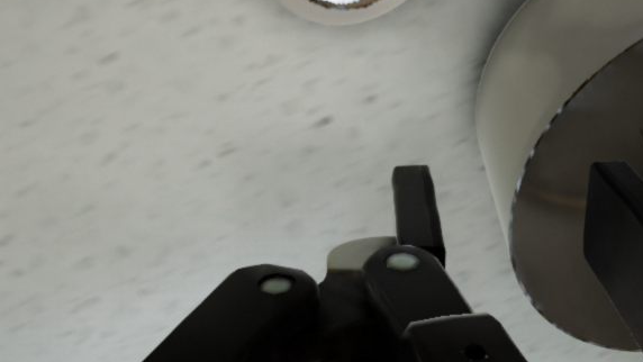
(1) Point (x=613, y=360) right of the gripper?
A. Yes
B. No
Solution: A
(2) to point at point (x=311, y=130) how must the gripper move in left right and up down
A. left by 4.0 cm, up by 0.2 cm
B. right by 4.0 cm, up by 0.2 cm
Solution: A
(3) By how much, and which way, is point (x=333, y=89) off to the side of the gripper?
A. left by 3.5 cm
B. right by 3.5 cm
Solution: A
(4) How far forward along the tool axis does point (x=613, y=360) sit relative to the gripper's fingertips?
A. 6.4 cm
B. 12.7 cm
Solution: A
(5) In gripper-forward terms, how far away is point (x=333, y=89) from the tips?
A. 3.5 cm
B. 1.0 cm
C. 1.9 cm
Solution: A
